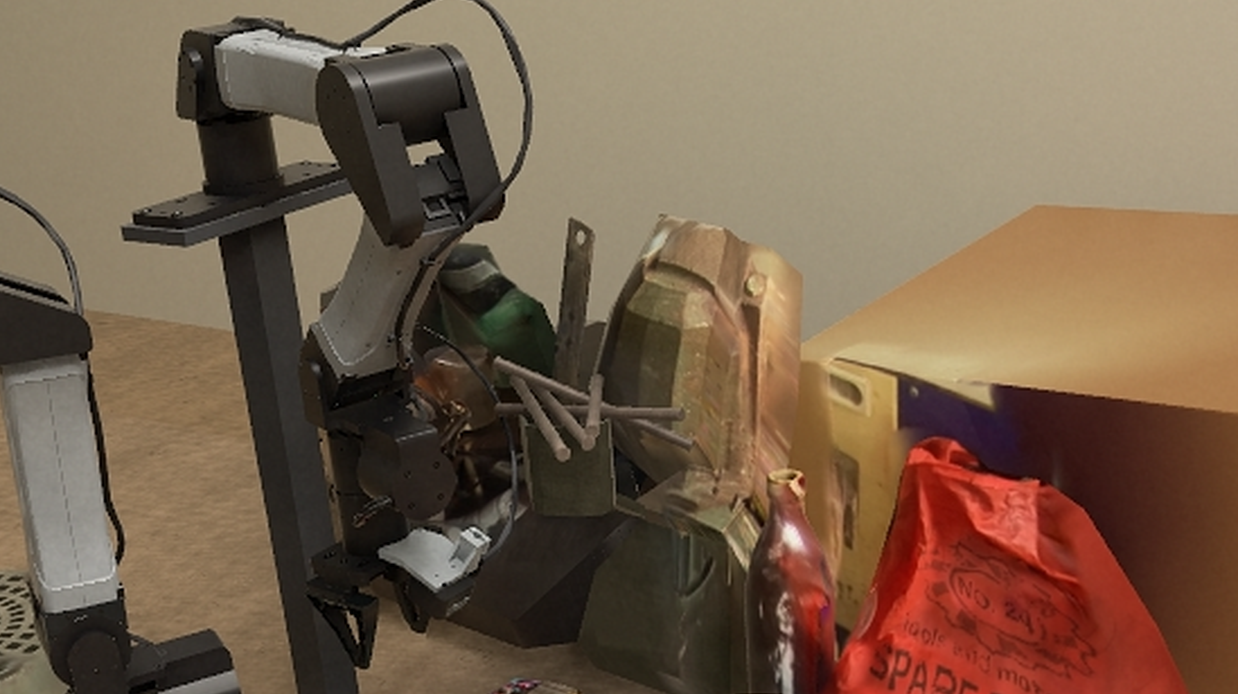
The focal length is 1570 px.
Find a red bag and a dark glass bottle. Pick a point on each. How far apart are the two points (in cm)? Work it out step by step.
Red bag: at (1045, 650), depth ≈ 125.0 cm
Dark glass bottle: at (788, 609), depth ≈ 130.1 cm
Difference across the image ≈ 19.7 cm
Depth difference = 130.1 − 125.0 = 5.1 cm
Distance = √(difference across the image² + depth difference²) = √(19.7² + 5.1²) = 20.3 cm
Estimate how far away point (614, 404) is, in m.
1.373
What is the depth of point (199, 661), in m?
1.139
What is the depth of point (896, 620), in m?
1.325
